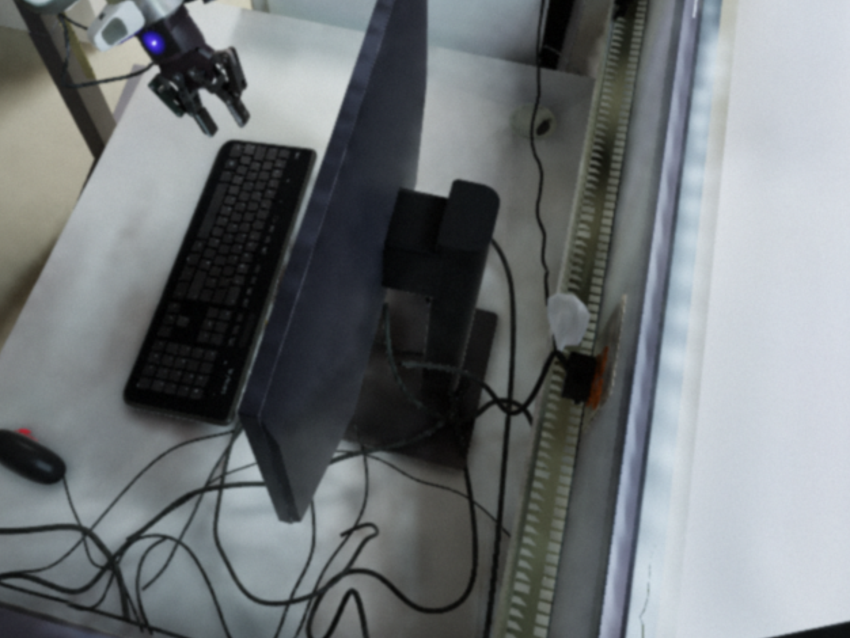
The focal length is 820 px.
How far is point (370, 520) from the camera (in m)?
1.050
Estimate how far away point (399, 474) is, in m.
1.075
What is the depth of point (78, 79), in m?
1.770
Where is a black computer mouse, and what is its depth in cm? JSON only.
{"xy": [45, 467], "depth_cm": 105.5}
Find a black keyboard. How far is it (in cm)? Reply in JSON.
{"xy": [207, 314], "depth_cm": 115.1}
